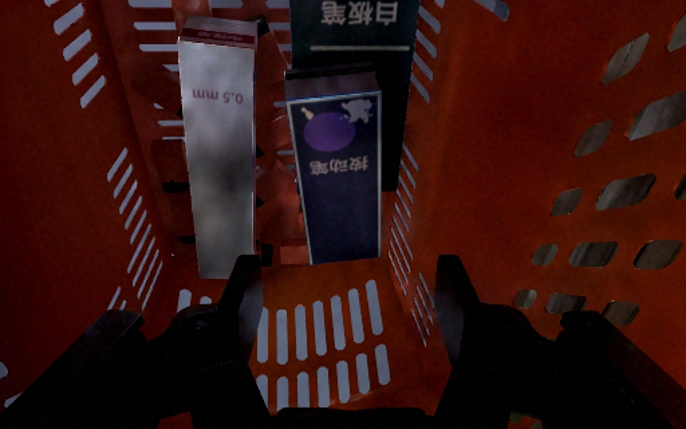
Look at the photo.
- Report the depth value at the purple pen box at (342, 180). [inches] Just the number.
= 11.8
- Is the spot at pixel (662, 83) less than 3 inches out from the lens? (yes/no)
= no
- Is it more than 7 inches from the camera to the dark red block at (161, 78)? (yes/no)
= yes
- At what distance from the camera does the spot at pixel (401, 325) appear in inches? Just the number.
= 15.8
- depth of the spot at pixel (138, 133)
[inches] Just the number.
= 14.0
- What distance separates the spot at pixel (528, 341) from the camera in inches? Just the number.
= 4.9
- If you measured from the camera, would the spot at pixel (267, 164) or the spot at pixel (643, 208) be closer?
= spot at pixel (643, 208)
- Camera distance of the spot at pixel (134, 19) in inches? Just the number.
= 12.0
